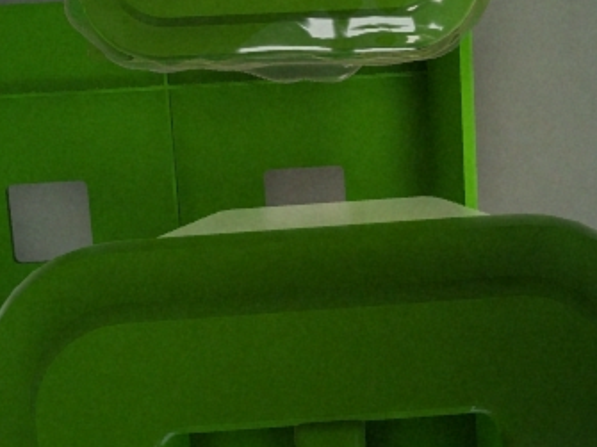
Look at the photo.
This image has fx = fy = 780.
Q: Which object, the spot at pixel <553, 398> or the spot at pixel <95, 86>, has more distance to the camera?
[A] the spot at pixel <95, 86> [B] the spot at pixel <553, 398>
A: [A] the spot at pixel <95, 86>
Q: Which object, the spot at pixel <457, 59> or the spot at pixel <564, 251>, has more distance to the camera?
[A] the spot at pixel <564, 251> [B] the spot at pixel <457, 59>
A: [B] the spot at pixel <457, 59>
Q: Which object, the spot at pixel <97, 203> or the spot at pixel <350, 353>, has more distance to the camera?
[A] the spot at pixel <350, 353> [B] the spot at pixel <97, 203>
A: [B] the spot at pixel <97, 203>
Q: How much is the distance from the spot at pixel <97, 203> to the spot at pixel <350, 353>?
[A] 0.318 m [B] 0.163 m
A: [B] 0.163 m
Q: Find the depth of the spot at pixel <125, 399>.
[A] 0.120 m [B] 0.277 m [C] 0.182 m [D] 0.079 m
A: [D] 0.079 m
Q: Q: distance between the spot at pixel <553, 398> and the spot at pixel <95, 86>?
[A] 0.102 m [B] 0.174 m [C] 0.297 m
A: [B] 0.174 m
